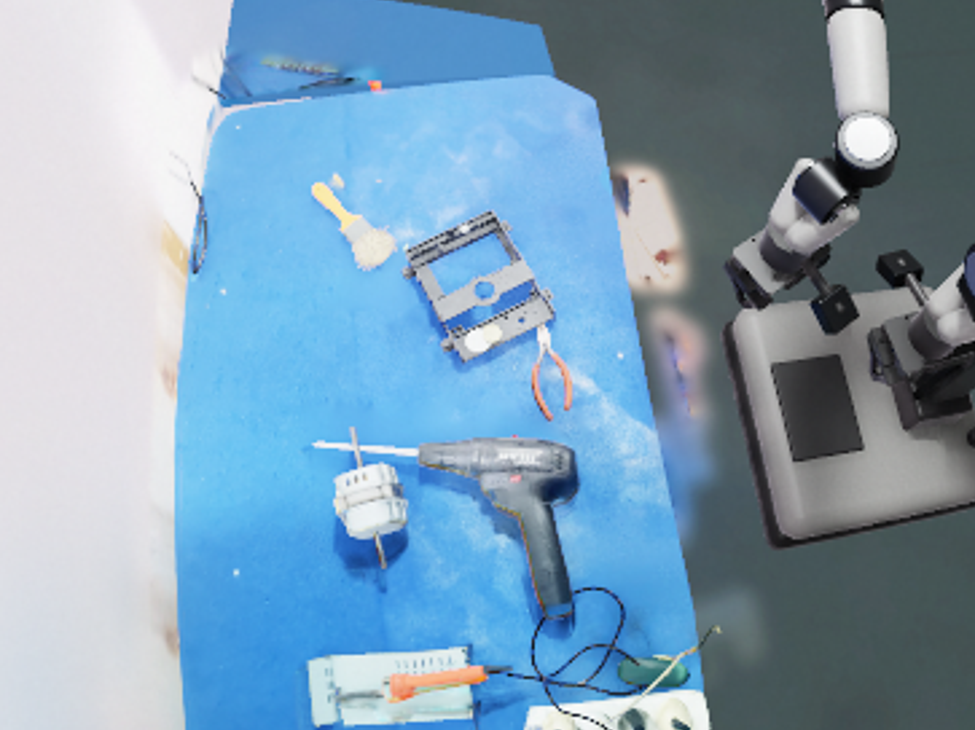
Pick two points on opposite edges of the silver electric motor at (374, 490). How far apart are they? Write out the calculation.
Actual size ~ 7.9 cm
Edges: (344, 521), (394, 471)
Size in the image = sqrt((394 - 344)**2 + (521 - 471)**2) = 71 px
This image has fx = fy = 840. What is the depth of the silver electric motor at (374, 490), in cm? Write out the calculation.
Depth = focal length * actual size / size in the image = 840 * 7.9 / 71 = 93.5 cm
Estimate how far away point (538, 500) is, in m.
0.929
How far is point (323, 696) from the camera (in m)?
0.886
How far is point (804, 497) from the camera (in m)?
1.510
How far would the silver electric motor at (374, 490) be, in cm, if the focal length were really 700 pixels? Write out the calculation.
Depth = focal length * actual size / size in the image = 700 * 7.9 / 71 = 77.9 cm
